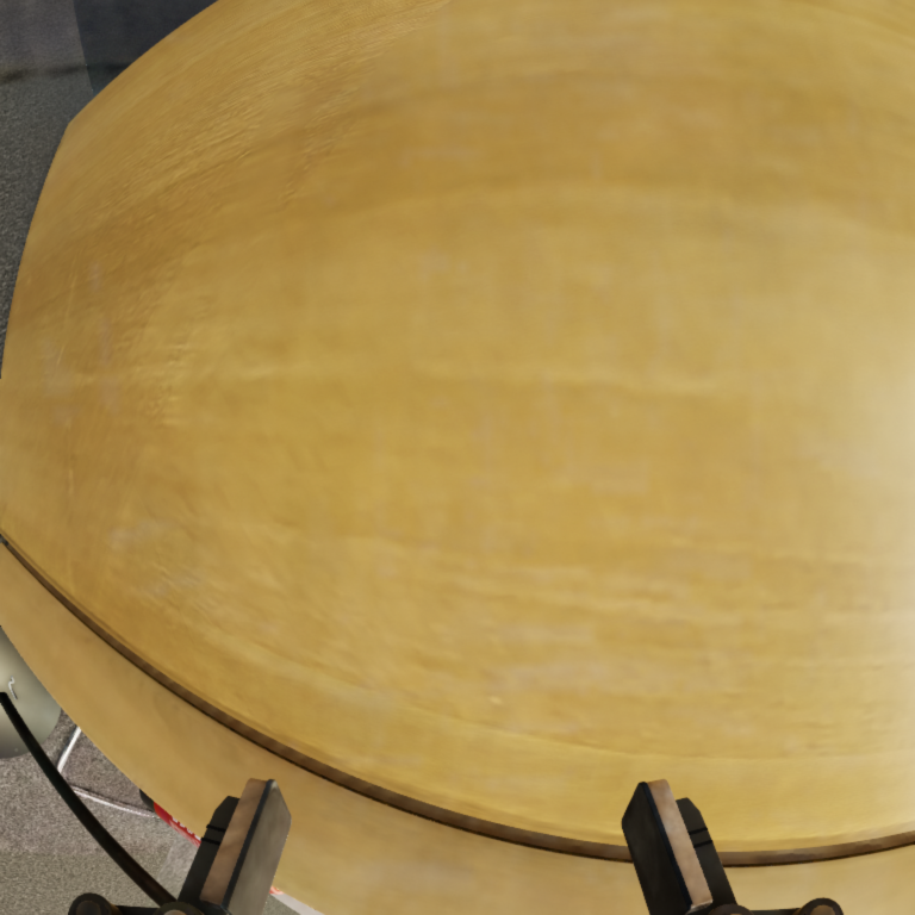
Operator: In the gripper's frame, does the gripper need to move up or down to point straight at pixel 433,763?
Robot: down
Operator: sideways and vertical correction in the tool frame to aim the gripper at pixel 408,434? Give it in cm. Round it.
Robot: 3 cm to the left, then 5 cm up
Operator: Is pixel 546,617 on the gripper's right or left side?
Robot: right
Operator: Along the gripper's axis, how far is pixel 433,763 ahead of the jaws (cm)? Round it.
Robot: ~13 cm
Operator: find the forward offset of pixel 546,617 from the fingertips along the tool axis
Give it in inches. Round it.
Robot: ~5 in
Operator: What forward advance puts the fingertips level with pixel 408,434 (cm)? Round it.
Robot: ~19 cm
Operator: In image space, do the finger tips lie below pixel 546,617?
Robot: yes
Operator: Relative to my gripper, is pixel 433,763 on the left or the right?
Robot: left
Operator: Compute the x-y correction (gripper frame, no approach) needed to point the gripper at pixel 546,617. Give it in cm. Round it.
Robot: 5 cm to the right, then 4 cm down
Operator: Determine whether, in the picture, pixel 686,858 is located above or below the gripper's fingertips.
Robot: below
